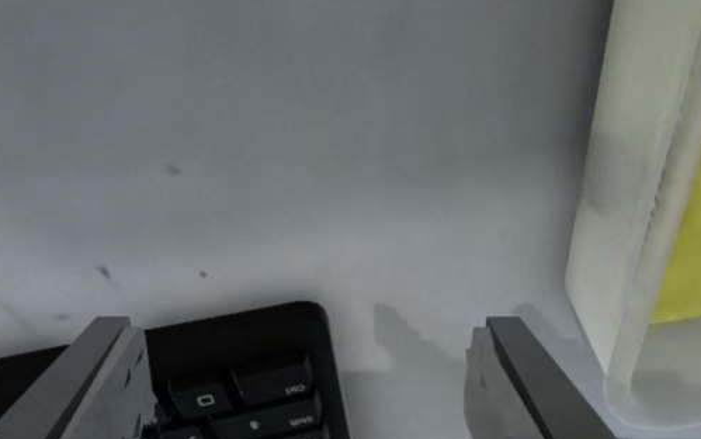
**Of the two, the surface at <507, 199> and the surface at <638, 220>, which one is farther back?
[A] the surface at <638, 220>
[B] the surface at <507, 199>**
[B]

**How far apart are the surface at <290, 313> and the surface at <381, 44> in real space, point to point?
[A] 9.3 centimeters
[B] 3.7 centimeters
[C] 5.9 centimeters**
[A]

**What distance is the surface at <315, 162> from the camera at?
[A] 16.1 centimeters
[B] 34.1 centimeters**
[A]

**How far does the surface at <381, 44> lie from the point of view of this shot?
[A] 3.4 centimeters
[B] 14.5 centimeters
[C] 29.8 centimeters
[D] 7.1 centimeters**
[B]

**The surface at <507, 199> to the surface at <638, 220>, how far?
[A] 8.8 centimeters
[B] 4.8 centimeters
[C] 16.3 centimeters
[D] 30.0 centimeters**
[B]

